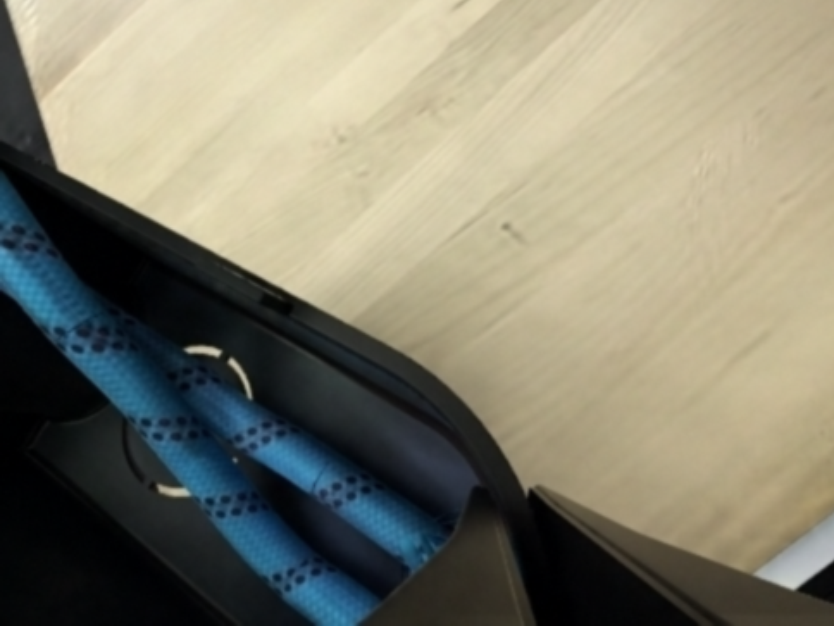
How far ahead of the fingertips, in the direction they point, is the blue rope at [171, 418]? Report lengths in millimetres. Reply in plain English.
23mm ahead.
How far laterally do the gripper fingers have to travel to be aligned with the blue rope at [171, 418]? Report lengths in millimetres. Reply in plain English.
Probably 77mm left.
